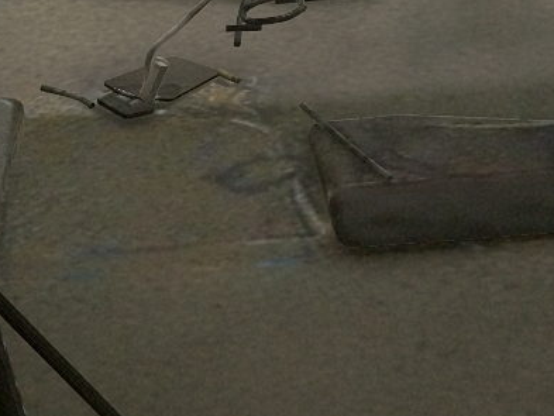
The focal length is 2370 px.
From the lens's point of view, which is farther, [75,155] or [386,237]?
[75,155]

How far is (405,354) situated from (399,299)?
102 millimetres

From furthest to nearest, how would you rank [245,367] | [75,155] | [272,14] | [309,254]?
[272,14] > [75,155] > [309,254] > [245,367]

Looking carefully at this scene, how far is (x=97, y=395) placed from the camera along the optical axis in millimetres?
2250

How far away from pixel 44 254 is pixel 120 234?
0.09 metres

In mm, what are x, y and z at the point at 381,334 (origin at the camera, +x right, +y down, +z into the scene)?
(115, 140, 2612)

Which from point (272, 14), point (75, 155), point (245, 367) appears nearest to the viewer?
point (245, 367)

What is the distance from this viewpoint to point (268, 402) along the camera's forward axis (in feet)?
8.29

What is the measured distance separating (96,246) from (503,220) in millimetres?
482

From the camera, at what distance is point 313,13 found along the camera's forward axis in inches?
127.22

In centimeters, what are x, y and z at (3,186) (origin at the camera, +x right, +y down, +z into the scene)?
(-33.5, -2.6, 289.6)

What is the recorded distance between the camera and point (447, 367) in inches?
100.55

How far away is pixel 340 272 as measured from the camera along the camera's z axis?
2716 millimetres

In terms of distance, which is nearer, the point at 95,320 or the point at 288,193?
the point at 95,320

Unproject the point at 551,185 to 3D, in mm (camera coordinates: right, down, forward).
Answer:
(317, -26, 2737)

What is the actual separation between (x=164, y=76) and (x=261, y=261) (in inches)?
15.64

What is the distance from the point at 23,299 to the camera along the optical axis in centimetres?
272.4

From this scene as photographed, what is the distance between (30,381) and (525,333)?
0.54 meters

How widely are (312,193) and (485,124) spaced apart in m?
0.23

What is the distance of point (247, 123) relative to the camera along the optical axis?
3006 millimetres

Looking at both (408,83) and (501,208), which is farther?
(408,83)

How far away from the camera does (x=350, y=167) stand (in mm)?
2805

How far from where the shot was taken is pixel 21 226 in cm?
285.2
